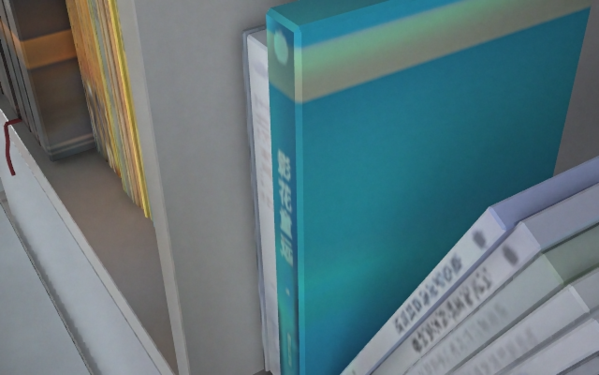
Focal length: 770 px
- In this picture, how far from the camera is the surface at (207, 144)?
- Estimated at 33.4 centimetres.
- How far is the surface at (343, 311) to the surface at (62, 153)?
- approx 33.0 centimetres
- From the camera's point of view, which is nearer: the surface at (360, 187) or the surface at (297, 98)?
- The surface at (297, 98) is closest.
- I'm wondering how far the shelved book near (130, 158) is from the surface at (360, 187).
- 25.0 centimetres or so.
- How far off is the shelved book near (130, 158) from whoever took this picture?
- It's roughly 53.7 centimetres from the lens.
- Range to the surface at (271, 236)?
- About 36.2 centimetres.
- Order the surface at (62, 153) and the surface at (343, 311) by distance to the camera: which is closest?
- The surface at (343, 311) is closest.
- I want to know how far the surface at (39, 208) is from the camera.
- About 68.2 centimetres.
